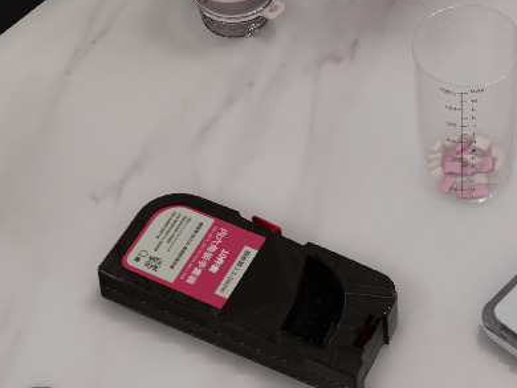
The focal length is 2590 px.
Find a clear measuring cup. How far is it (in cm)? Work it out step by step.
Position in the image: (447, 74)
Endpoints: (467, 3), (467, 204)
Apparent size = 204 - 3 = 201 px
Actual size ~ 16.5 cm
Depth = focal length * actual size / apparent size = 2590 * 16.5 / 201 = 212.6 cm
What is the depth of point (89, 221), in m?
2.05
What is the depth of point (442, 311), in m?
1.97
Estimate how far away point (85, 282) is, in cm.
201.2
